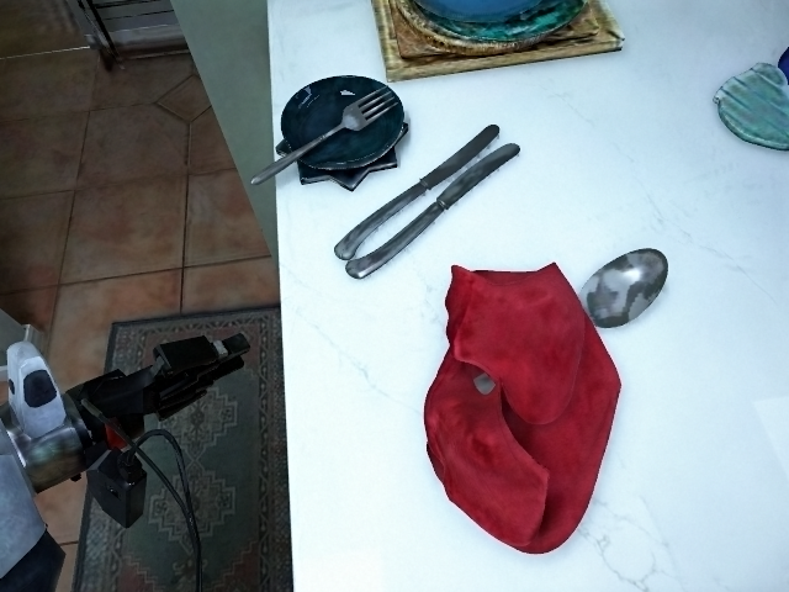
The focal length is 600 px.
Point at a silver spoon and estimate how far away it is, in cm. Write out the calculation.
Position in the image: (629, 279)
Edges: (586, 313), (666, 260)
Size in the image = √((666 - 586)² + (313 - 260)²) = 96 px
Real size ≈ 8.0 cm
Depth = focal length × real size / size in the image = 600 × 8.0 / 96 = 50.0 cm
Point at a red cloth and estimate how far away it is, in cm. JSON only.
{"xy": [528, 463], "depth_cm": 38.2}
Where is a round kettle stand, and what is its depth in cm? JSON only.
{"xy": [475, 47], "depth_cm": 66.8}
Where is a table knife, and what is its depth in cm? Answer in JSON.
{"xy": [377, 260], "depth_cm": 56.5}
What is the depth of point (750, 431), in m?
0.475
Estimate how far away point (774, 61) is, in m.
0.686
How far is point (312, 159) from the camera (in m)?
0.619
